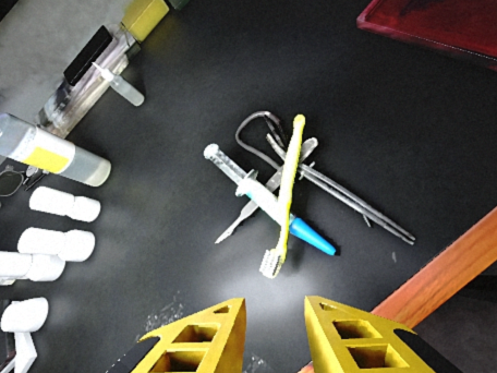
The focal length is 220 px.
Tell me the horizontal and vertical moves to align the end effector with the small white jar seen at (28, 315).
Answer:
left: 303 millimeters / down: 152 millimeters
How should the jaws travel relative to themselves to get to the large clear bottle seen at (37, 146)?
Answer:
left: 269 millimeters / up: 46 millimeters / forward: 193 millimeters
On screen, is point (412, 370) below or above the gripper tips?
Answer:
below
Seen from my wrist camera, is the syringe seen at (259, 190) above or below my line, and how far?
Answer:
up: 15 millimeters
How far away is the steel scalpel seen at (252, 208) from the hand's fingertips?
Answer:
about 128 millimeters
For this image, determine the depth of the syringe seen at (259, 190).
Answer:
about 196 millimeters
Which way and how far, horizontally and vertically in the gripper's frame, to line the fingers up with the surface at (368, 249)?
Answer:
right: 77 millimeters / down: 21 millimeters
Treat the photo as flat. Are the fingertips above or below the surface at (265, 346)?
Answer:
above
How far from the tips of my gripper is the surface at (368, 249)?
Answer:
about 110 millimeters
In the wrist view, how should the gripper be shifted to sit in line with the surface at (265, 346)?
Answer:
left: 6 millimeters / down: 99 millimeters
